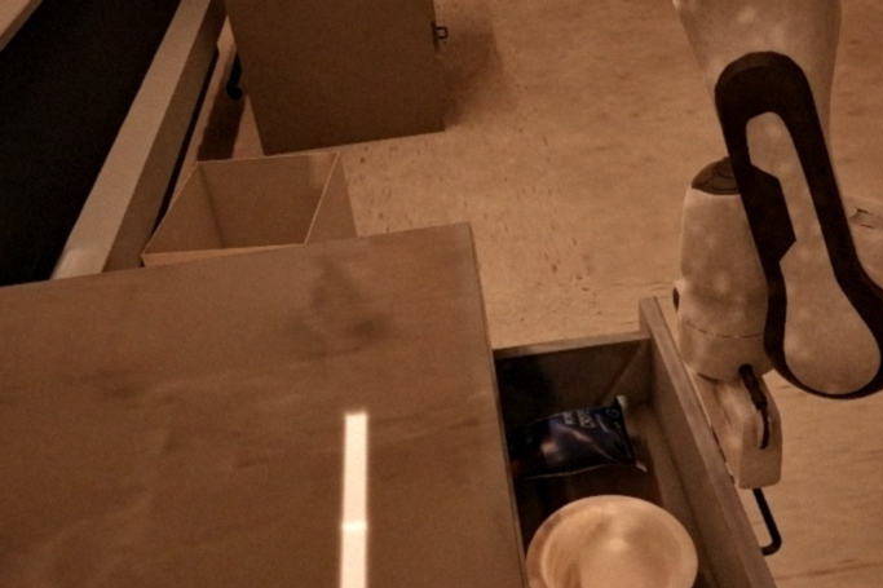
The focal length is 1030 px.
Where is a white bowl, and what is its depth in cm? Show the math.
Pixel: (641, 557)
Opposite edges: (526, 557), (696, 557)
Size in pixels = 696 - 526 = 170 px
Physical size ~ 15.0 cm
Depth = focal length * physical size / size in pixels = 1030 * 15.0 / 170 = 90.9 cm
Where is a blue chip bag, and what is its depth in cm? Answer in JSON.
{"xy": [555, 437], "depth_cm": 101.0}
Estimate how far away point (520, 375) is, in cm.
110.1
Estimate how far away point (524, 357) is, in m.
1.088
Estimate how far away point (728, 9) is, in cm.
66.0
